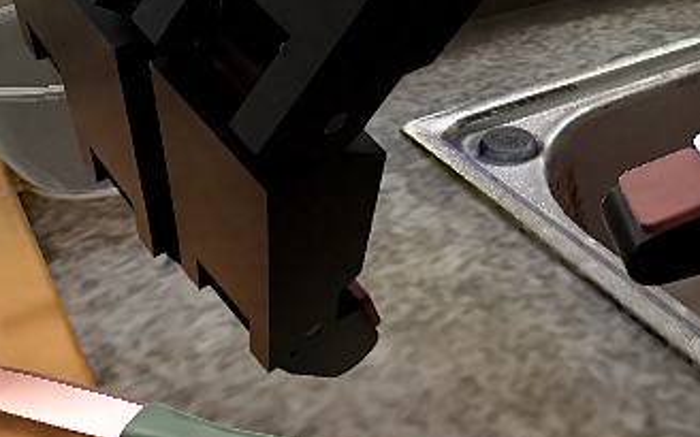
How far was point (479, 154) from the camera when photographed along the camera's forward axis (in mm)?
436

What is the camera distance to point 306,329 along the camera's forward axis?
0.158m

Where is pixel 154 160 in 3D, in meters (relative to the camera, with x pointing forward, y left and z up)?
(0.154, 0.033, 0.010)

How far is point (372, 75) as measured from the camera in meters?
0.111

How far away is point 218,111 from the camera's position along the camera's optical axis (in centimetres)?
12.3

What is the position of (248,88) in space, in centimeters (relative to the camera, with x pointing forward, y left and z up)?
(11.5, 1.3, 1.7)

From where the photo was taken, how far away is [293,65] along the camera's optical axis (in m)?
0.105

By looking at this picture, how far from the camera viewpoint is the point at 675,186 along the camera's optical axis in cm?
18.7

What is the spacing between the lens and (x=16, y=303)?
13.14 inches

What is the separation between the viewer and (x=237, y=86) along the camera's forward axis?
117 millimetres

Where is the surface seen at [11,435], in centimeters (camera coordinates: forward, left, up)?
(27.8, 10.0, -6.6)

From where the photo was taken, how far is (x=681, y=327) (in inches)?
11.93
